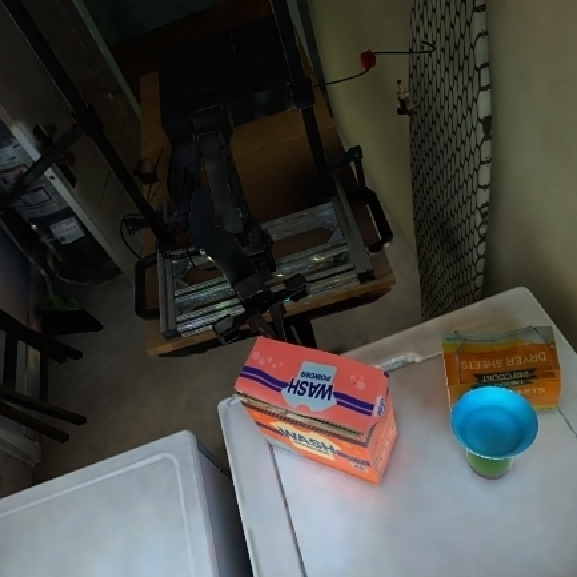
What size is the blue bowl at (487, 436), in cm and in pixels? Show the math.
Real size ≈ 10.8 cm
Opposite edges: (494, 386), (494, 458)
Size in the image = 458 - 386 = 72 px
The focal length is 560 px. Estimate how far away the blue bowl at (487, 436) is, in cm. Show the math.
Distance = focal length · real size / size in the image = 560 · 10.8 / 72 = 84.0 cm
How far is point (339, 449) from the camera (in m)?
0.914
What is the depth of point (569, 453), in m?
0.937
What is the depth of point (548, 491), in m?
0.910
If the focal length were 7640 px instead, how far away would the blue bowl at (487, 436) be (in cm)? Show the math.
Distance = focal length · real size / size in the image = 7640 · 10.8 / 72 = 1146.0 cm
